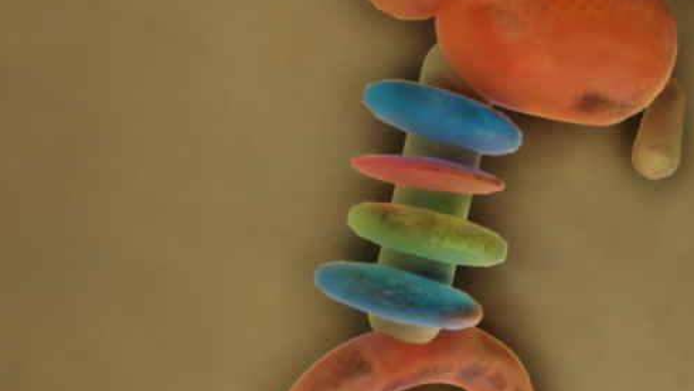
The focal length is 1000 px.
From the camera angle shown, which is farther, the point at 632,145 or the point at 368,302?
the point at 632,145

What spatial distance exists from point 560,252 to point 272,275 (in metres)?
0.056

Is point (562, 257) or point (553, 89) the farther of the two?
point (562, 257)

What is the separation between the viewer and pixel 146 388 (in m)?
0.187

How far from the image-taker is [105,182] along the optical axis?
181 millimetres

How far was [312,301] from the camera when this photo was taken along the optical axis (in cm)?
19.0

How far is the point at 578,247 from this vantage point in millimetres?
197

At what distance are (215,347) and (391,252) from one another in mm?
40

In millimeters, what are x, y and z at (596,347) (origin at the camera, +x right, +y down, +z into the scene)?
(50, 30, 201)

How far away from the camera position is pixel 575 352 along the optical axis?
20.0 centimetres

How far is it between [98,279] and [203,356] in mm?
24

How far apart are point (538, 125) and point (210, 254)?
67 millimetres

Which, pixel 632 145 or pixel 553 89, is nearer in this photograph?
pixel 553 89

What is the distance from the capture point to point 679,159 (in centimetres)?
19.0

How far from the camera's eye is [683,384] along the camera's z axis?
0.672 ft

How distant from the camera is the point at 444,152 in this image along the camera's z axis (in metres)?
0.172

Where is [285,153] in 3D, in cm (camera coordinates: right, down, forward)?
(-1.1, -0.8, 18.6)
